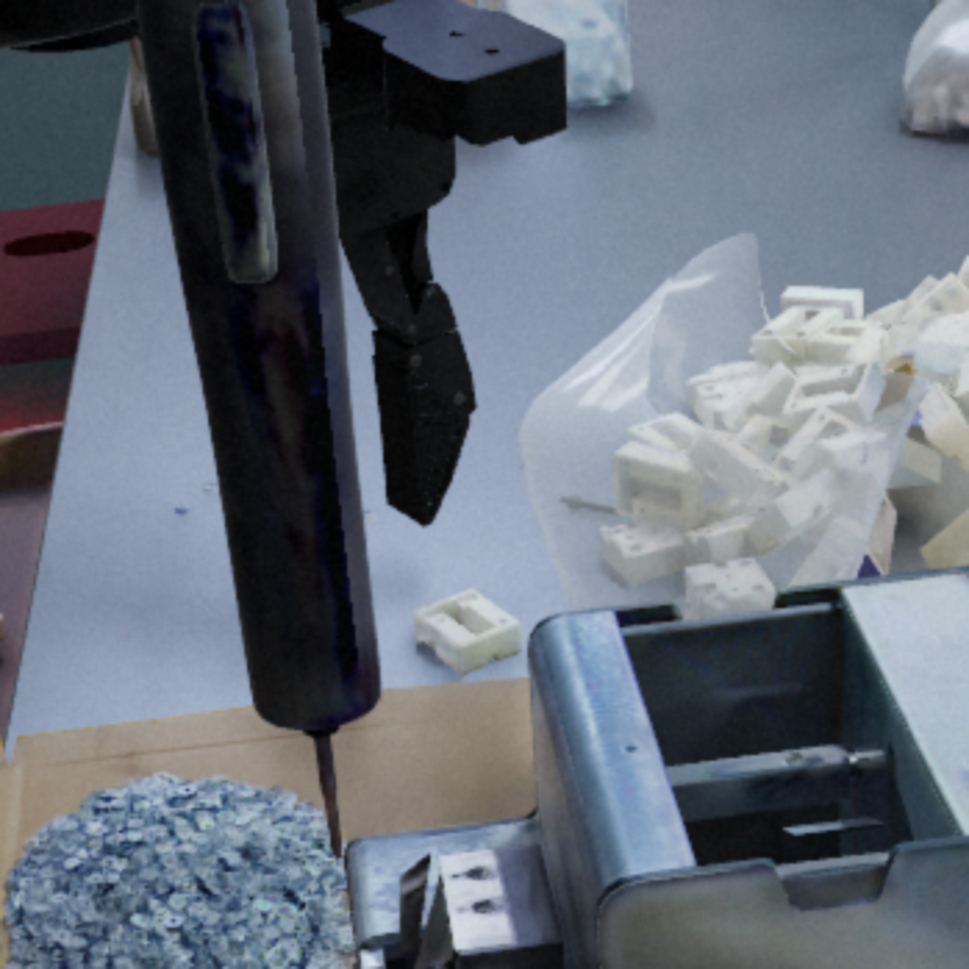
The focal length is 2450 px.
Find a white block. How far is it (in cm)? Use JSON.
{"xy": [476, 634], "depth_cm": 94.4}
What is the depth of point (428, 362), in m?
0.923
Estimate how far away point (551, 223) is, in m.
1.319
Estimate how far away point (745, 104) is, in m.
1.460
